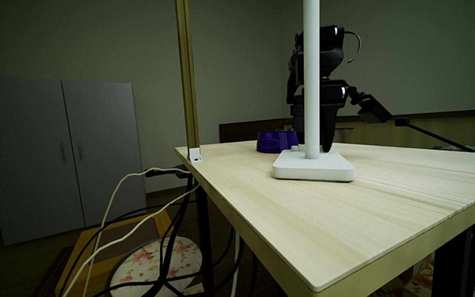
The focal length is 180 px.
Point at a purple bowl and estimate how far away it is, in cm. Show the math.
Position in the image: (279, 140)
Opposite edges: (256, 142), (297, 142)
Span in pixels = 297 - 256 = 41 px
Physical span: about 8.7 cm
Distance = focal length * physical span / span in pixels = 180 * 8.7 / 41 = 38.2 cm
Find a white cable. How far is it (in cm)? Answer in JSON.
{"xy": [132, 231], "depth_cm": 21.8}
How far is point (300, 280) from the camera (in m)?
0.073
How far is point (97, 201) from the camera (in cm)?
149.4
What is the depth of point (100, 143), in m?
1.471
